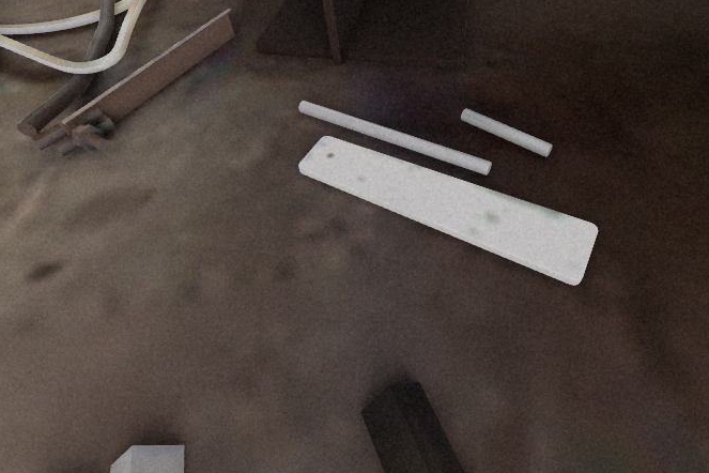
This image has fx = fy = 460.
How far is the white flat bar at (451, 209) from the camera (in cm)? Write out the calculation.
True size ≈ 20.1 cm
Edges: (301, 160), (590, 256)
Size in the image = √((590 - 301)² + (256 - 160)²) = 305 px
Depth = focal length × true size / size in the image = 460 × 20.1 / 305 = 30.3 cm
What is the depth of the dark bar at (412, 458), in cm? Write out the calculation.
True size ≈ 3.2 cm
Edges: (385, 472), (448, 441)
Size in the image = √((448 - 385)² + (472 - 441)²) = 70 px
Depth = focal length × true size / size in the image = 460 × 3.2 / 70 = 21.0 cm
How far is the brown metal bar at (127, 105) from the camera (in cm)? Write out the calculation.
True size ≈ 19.1 cm
Edges: (57, 152), (235, 35)
Size in the image = √((235 - 57)² + (152 - 35)²) = 213 px
Depth = focal length × true size / size in the image = 460 × 19.1 / 213 = 41.2 cm
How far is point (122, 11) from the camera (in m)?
0.49
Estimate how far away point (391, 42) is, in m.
0.43
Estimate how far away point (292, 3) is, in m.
0.48
